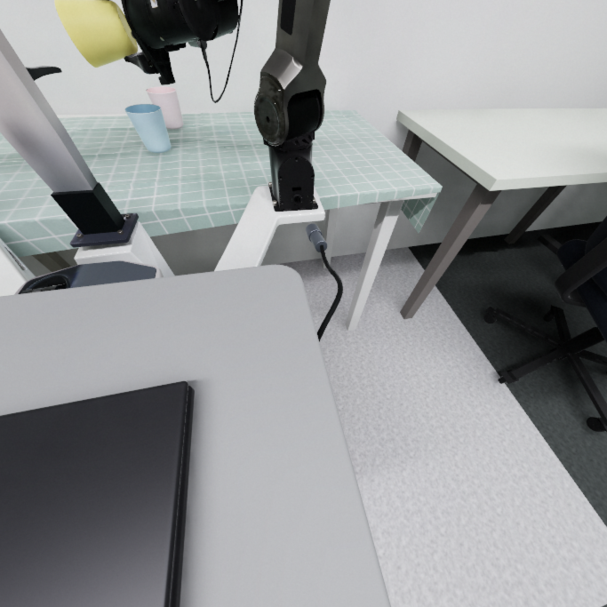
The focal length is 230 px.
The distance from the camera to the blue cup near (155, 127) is 581 millimetres.
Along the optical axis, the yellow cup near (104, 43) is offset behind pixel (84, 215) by 83 millimetres.
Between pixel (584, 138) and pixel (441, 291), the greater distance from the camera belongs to pixel (441, 291).
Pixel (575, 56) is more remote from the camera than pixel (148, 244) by 513 millimetres.
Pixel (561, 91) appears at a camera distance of 1008 millimetres.
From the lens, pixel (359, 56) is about 805 millimetres away.
